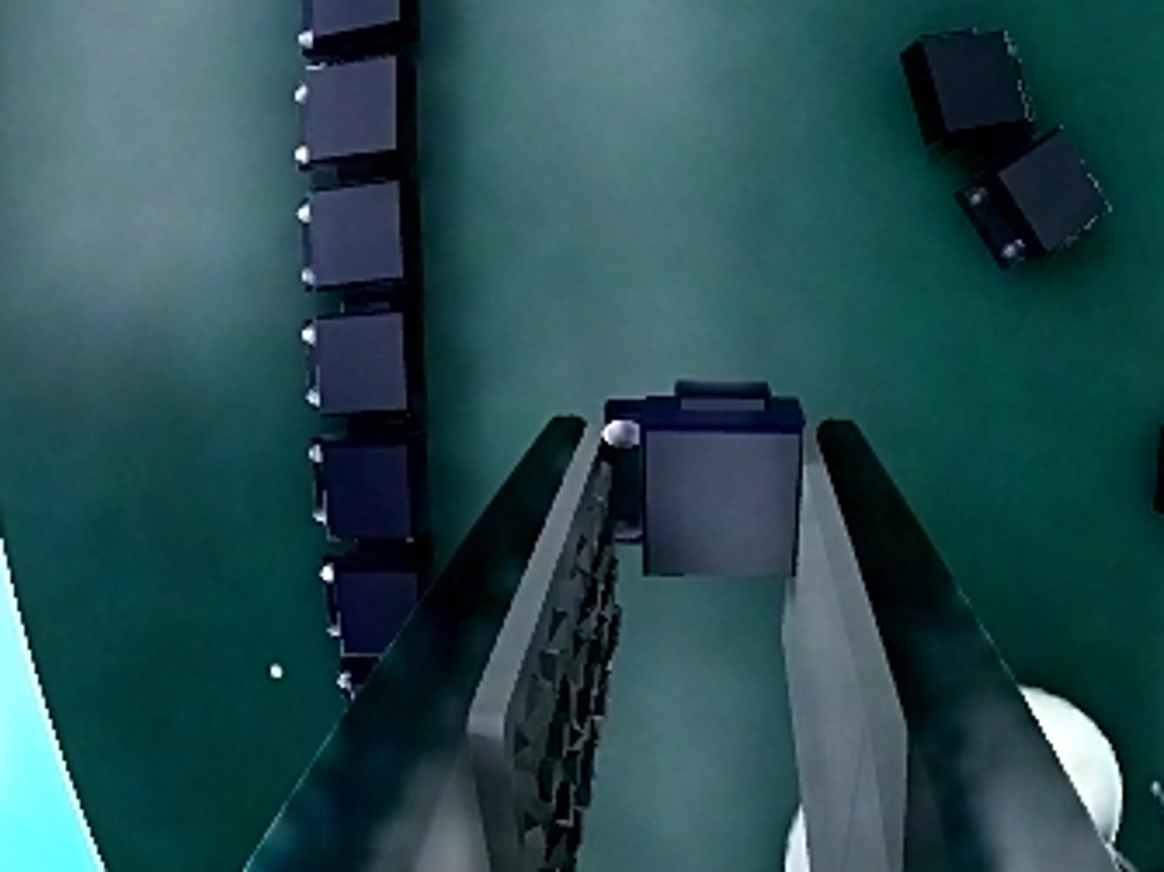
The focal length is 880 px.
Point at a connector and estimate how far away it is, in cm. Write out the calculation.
Position in the image: (738, 463)
Opposite edges: (705, 383), (705, 576)
Apparent span = 576 − 383 = 193 px
Physical span ≈ 1.8 cm
Distance from the camera = focal length × physical span ÷ apparent span = 880 × 1.8 ÷ 193 = 8.2 cm
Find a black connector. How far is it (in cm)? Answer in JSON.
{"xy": [960, 78], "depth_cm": 11.2}
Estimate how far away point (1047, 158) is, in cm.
11.5
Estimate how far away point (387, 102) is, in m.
0.110
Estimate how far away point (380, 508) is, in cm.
12.7
